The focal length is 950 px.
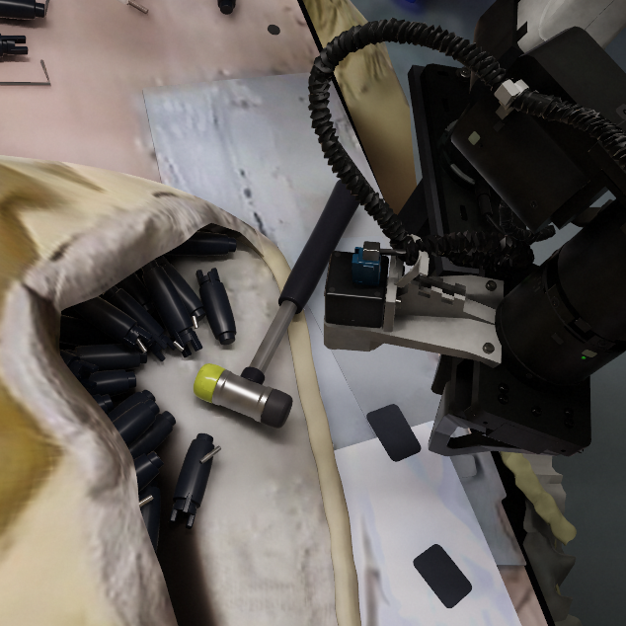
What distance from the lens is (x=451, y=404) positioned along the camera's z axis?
47.5 cm

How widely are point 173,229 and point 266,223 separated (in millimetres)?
133

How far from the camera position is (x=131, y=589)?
17.82 inches

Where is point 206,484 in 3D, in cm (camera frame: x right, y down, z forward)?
(-6.6, 10.6, 57.8)

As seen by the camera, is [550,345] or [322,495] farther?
[322,495]

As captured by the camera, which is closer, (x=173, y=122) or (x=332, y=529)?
(x=332, y=529)

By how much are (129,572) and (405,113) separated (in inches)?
43.22

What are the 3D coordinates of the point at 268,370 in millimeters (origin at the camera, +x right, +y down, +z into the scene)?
(-31, 39, 642)

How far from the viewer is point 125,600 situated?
17.65 inches

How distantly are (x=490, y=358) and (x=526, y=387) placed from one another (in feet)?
0.08

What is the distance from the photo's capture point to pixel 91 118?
2.322 feet

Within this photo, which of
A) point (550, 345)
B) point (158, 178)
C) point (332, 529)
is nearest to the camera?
point (550, 345)

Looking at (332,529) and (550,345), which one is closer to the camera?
(550,345)

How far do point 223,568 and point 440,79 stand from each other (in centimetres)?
46.9

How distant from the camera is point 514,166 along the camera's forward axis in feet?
1.36

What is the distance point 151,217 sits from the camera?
22.66 inches

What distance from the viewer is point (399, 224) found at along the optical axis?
17.49 inches

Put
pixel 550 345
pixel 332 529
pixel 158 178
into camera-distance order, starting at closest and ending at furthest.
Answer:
pixel 550 345
pixel 332 529
pixel 158 178

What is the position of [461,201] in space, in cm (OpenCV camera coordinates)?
(11.9, -8.9, 76.5)

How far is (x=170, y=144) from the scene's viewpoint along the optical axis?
0.72m

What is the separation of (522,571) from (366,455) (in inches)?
5.15

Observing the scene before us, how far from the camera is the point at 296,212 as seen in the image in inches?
28.37

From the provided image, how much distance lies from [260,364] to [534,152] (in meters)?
0.27
